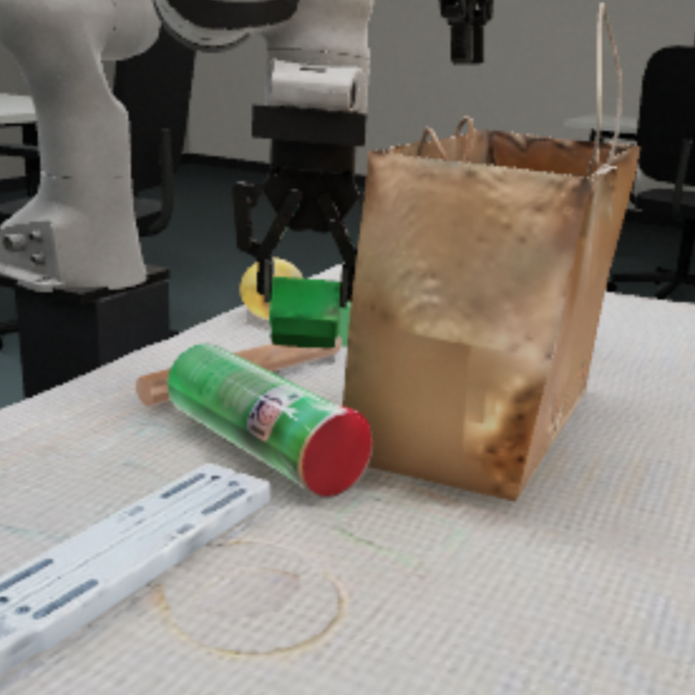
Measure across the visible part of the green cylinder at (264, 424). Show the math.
Real size ≈ 6.6 cm
Opposite edges: (251, 453), (287, 380)
Apparent size = √((287 − 251)² + (453 − 380)²) = 81 px
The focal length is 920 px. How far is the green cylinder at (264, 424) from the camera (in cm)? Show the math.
Distance = focal length × real size / apparent size = 920 × 6.6 / 81 = 75.0 cm
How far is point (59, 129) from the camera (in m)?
1.131
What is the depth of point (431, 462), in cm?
75.0
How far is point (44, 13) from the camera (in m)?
1.026
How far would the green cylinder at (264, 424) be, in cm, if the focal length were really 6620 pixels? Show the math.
Distance = focal length × real size / apparent size = 6620 × 6.6 / 81 = 539.4 cm
